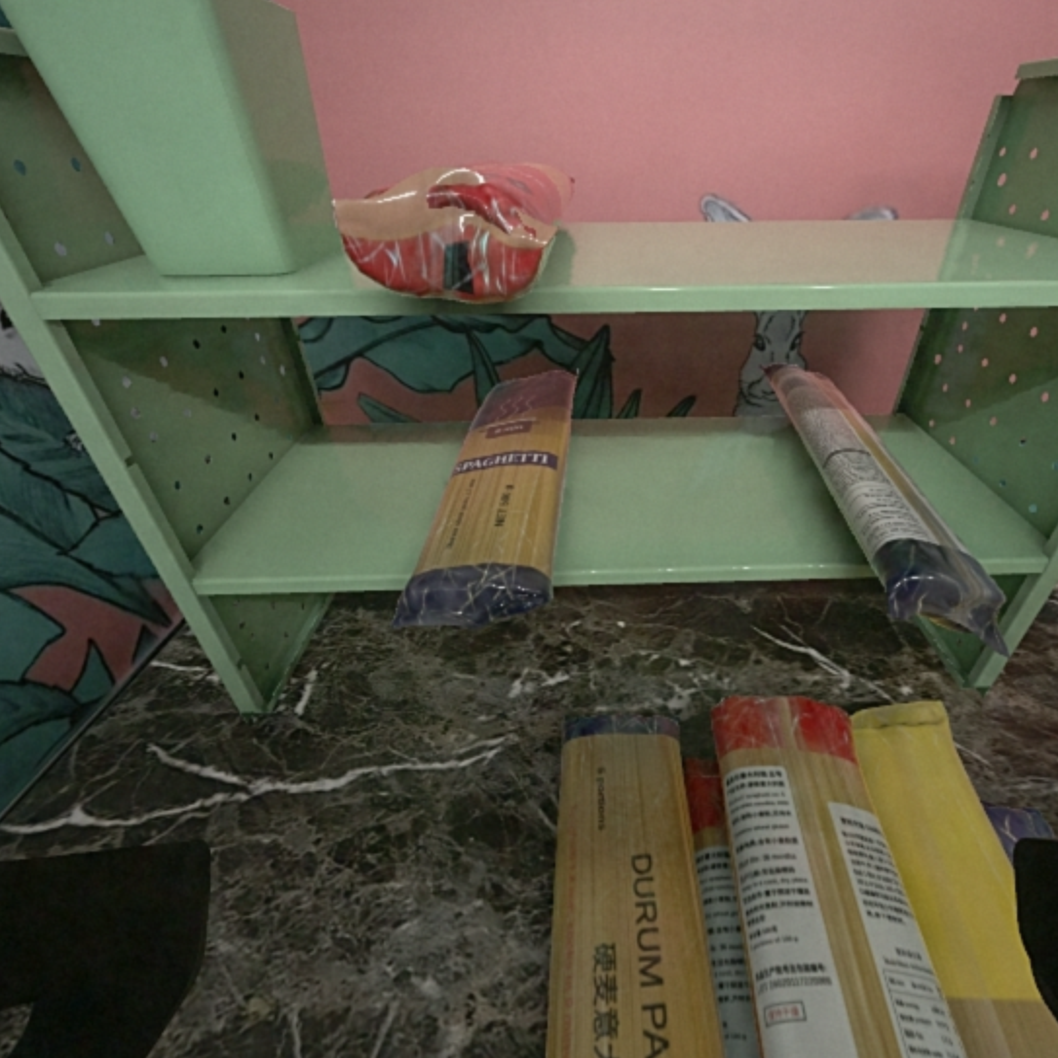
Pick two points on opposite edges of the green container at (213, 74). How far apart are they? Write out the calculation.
True span: about 10.5 cm
Edges: (85, 151), (297, 26)
Span in the image = sqrt((297 - 85)^2 + (151 - 26)^2) = 246 px
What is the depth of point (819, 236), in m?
0.327
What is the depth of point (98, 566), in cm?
43.4
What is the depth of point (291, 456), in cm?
41.4
